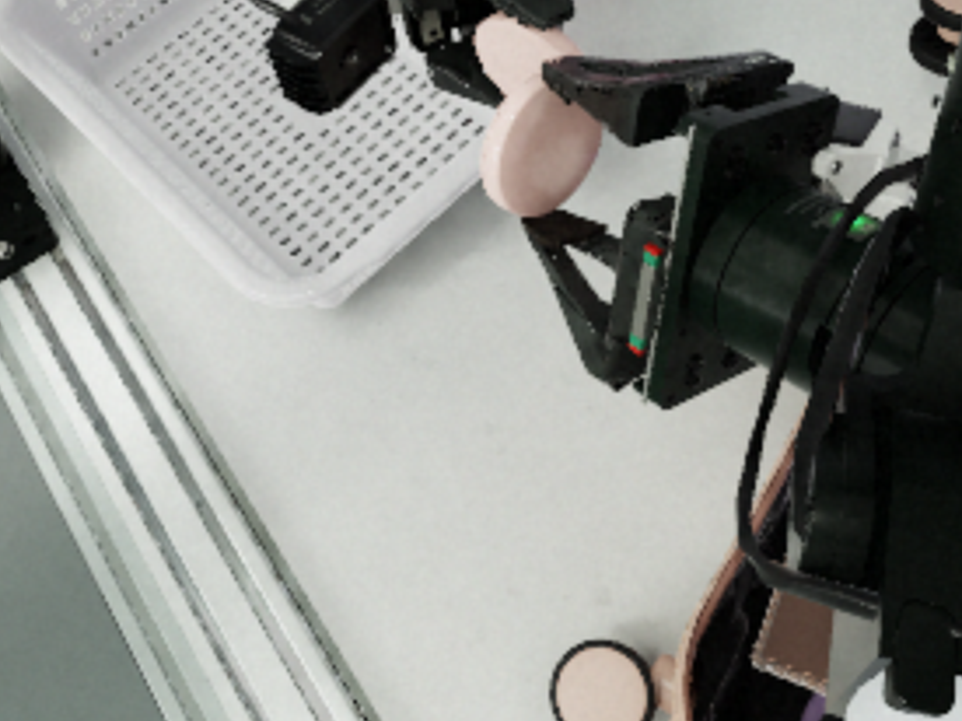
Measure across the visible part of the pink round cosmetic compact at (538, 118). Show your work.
Actual size: about 7.1 cm
Opposite edges: (536, 28), (542, 213)
Apparent size = sqrt((542 - 536)^2 + (213 - 28)^2) = 185 px
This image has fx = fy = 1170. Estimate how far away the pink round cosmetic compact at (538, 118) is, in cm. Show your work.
Distance from the camera = focal length * actual size / apparent size = 1170 * 7.1 / 185 = 44.9 cm
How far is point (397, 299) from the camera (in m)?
0.792
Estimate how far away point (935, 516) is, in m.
0.240
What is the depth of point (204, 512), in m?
0.719
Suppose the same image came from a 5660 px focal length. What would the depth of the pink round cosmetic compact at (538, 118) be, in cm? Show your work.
Distance from the camera = focal length * actual size / apparent size = 5660 * 7.1 / 185 = 217.2 cm
